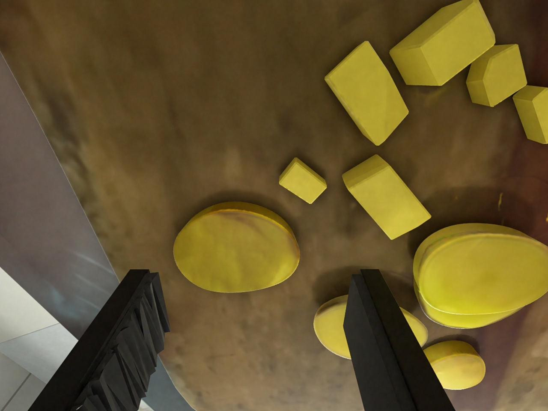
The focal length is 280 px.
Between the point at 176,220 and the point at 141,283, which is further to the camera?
the point at 176,220

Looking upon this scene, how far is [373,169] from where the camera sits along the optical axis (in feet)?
0.319

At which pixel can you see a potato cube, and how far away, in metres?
(506,70), 0.087 metres

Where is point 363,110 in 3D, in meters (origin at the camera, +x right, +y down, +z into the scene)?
(0.028, -0.030, 0.087)

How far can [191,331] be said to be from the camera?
16.4 cm

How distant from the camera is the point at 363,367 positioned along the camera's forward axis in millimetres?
82

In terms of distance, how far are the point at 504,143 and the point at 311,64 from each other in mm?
83

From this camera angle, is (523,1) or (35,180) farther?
(35,180)

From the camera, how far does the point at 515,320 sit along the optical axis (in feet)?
0.517

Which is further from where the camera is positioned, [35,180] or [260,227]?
[35,180]

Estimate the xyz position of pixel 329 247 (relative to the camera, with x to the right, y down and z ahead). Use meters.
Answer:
(0.027, 0.020, 0.134)

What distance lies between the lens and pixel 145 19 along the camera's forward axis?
0.090 metres

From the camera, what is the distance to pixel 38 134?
133mm

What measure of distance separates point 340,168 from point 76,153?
0.107 meters

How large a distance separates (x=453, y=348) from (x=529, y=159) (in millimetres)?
112

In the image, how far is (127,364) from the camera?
0.075 metres

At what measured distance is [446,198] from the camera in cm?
12.1

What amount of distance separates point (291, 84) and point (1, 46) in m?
0.099
